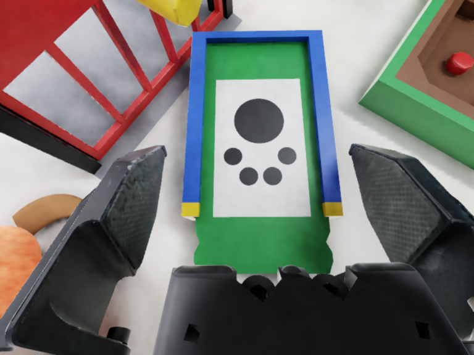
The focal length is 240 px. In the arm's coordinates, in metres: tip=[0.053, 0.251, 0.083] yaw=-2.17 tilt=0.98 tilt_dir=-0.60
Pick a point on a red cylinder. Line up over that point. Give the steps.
Red cylinder: at (465, 60)
Going straight down, the gripper lands at: (256, 154)
Offset right in the picture ≈ 0.124 m
Offset up in the picture ≈ 0.062 m
Picture right, in the arm's axes = (cos(yaw), sin(yaw)) = (cos(-2.17), sin(-2.17)) = (-0.564, -0.826)
Picture up, in the arm's axes = (-sin(yaw), cos(yaw)) = (0.826, -0.564)
Move = offset right × picture right + offset up × picture up = 0.124 × (-0.564, -0.826) + 0.062 × (0.826, -0.564) = (-0.019, -0.137) m
New position = tip + move = (0.053, 0.251) + (-0.019, -0.137) = (0.034, 0.114) m
Distance to move = √((-0.019)² + (-0.137)²) = 0.138 m
Lined up before the move (within 0.02 m)? 0.138 ≥ 0.02, so no
